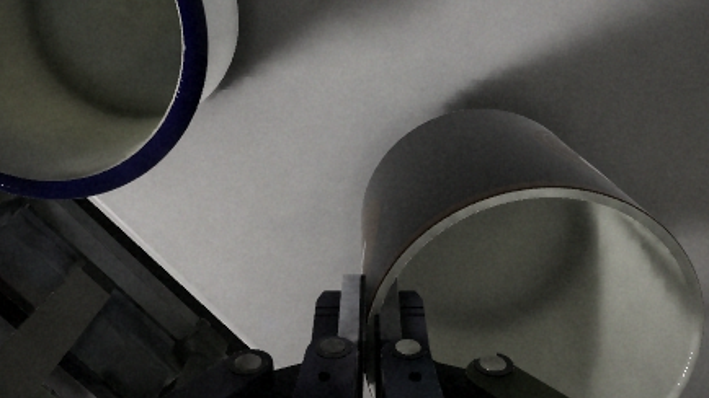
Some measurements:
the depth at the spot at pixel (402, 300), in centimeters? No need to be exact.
18 centimeters.
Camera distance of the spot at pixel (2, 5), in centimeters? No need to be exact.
24 centimeters.
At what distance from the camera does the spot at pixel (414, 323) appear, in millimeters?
173 millimeters.
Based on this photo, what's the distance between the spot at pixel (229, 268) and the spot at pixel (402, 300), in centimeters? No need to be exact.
12 centimeters.
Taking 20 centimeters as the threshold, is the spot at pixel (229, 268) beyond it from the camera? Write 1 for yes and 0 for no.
1
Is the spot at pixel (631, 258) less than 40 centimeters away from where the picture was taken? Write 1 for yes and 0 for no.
1
